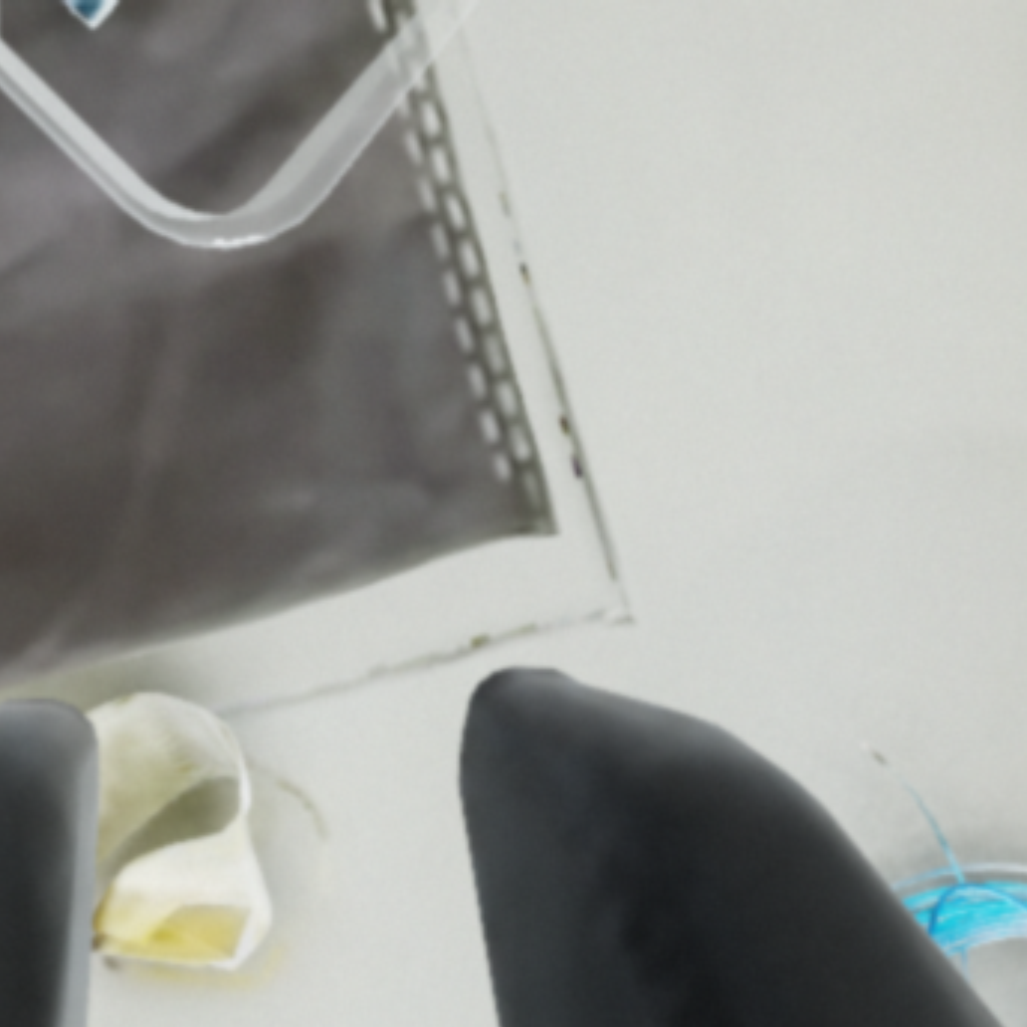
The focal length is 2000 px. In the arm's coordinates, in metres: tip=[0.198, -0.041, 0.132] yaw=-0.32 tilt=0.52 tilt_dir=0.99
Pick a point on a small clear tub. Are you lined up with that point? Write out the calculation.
Small clear tub: pixel (377, 97)
Where the gripper would land: (35, 616)
Error right in the image: about 0.034 m
Error up in the image: about 0.056 m
Image right, in the arm's axes = (cos(yaw), sin(yaw)) = (cos(-0.32), sin(-0.32)) = (0.949, -0.315)
Image up, in the arm's axes = (-sin(yaw), cos(yaw)) = (0.315, 0.949)
Move = error right * image right + error up * image up = 0.034 * (0.949, -0.315) + 0.056 * (0.315, 0.949) = (0.050, 0.042) m
New position = tip + move = (0.198, -0.041) + (0.050, 0.042) = (0.248, 0.001) m
Distance to move = sqrt(0.050^2 + 0.042^2) = 0.065 m
Lined up (within 0.02 m)? 0.065 >= 0.02, so no
